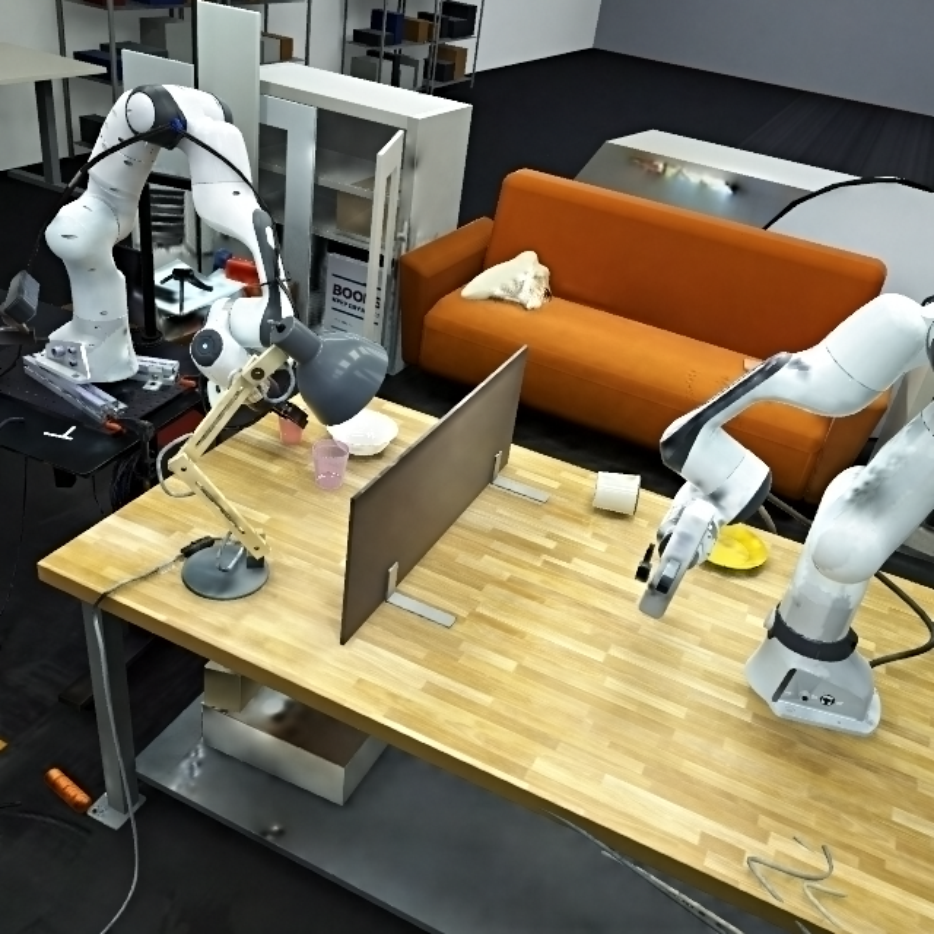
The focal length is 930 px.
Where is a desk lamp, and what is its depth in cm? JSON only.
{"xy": [334, 367], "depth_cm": 141.5}
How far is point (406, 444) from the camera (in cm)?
210.9
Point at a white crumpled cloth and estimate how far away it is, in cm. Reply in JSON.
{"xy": [521, 282], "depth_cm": 376.6}
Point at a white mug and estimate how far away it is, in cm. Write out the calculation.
Pixel: (618, 492)
Edges: (595, 488), (639, 496)
Size in pixels = sqrt((639 - 595)**2 + (496 - 488)**2) = 45 px
Actual size ~ 9.1 cm
Distance from the camera = focal length * actual size / size in pixels = 930 * 9.1 / 45 = 188.1 cm
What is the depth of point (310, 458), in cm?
200.2
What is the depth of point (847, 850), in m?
1.315
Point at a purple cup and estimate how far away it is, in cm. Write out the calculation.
Pixel: (324, 463)
Edges: (331, 439), (331, 488)
Size in pixels = 488 - 439 = 49 px
Actual size ~ 10.4 cm
Distance from the camera = focal length * actual size / size in pixels = 930 * 10.4 / 49 = 197.4 cm
